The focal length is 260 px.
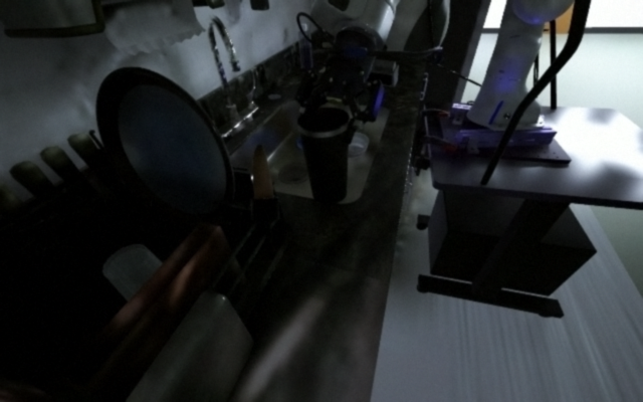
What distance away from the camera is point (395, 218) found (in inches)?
19.65

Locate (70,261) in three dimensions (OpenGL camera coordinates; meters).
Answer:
(-0.447, -0.108, -0.461)

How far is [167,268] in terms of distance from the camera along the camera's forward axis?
0.927 ft

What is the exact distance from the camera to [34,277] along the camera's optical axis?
1.412ft

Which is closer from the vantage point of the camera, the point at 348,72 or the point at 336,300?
the point at 336,300

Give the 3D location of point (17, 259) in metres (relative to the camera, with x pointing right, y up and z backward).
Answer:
(-0.477, -0.092, -0.406)

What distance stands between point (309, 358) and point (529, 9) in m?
0.866

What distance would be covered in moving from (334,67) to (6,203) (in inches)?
21.30

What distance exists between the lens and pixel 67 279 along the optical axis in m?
0.433

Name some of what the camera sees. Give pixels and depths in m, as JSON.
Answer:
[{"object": "faucet spout", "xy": [213, 19], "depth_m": 0.576}, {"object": "brown utensil", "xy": [261, 178], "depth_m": 0.352}, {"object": "black cup", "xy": [329, 173], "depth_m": 0.453}]

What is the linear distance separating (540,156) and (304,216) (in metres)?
0.776

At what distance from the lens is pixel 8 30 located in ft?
1.108

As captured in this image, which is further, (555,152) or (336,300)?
(555,152)

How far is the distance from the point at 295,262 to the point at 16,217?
1.423 feet

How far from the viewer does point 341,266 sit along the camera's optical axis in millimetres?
427

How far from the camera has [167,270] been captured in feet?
0.929

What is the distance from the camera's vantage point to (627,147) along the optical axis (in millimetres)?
827

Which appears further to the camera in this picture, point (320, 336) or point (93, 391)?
point (320, 336)
